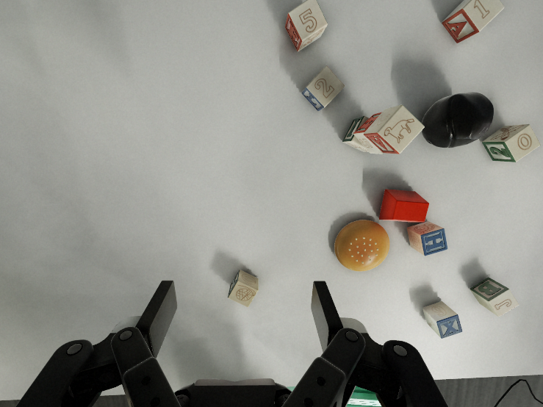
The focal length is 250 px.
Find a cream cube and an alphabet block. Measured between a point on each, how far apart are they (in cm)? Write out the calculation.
Cream cube: pixel (501, 148), depth ≈ 28.8 cm
Alphabet block: pixel (429, 242), depth ≈ 30.8 cm
Gap in the image plane ≈ 13.1 cm
Depth gap = 30.8 − 28.8 = 2.0 cm
Distance = √(gap in the image plane² + depth gap²) = √(13.1² + 2.0²) = 13.3 cm
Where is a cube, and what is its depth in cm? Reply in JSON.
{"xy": [475, 17], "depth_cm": 25.1}
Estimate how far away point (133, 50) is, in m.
0.287
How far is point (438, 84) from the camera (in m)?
0.294
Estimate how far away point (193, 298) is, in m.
0.362
